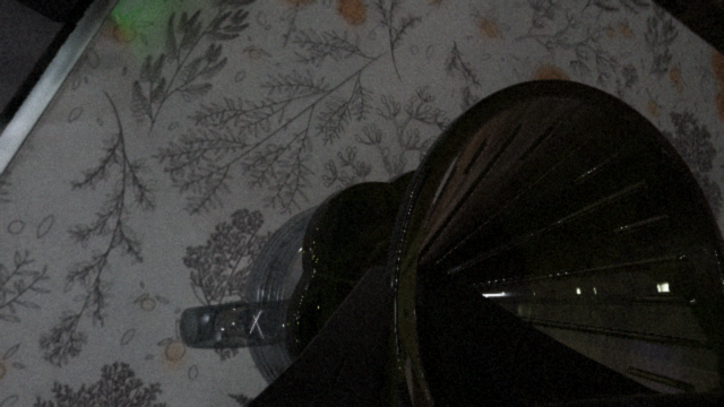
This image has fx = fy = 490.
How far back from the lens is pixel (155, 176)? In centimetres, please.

24.9

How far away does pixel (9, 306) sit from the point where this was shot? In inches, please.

8.5

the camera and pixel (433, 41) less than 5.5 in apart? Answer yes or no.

No.

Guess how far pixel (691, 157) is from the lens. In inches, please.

16.2

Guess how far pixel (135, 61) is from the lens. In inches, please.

10.1

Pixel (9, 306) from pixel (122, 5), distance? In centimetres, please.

15.8

